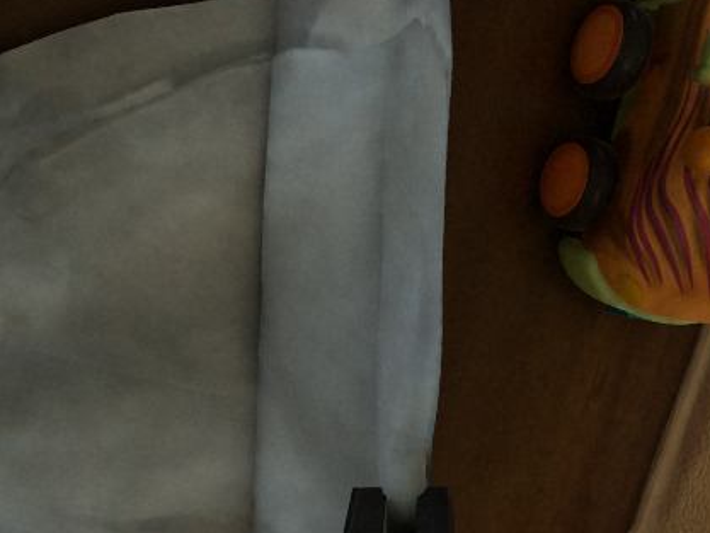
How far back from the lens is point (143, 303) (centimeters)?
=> Roughly 21.5 centimeters
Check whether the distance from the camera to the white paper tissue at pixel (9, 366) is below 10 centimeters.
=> No
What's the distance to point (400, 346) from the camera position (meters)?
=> Roughly 0.171 meters
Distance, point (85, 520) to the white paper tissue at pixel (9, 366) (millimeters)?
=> Roughly 49 millimeters
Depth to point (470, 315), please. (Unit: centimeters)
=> Roughly 26.3 centimeters
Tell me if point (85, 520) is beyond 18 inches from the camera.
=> No
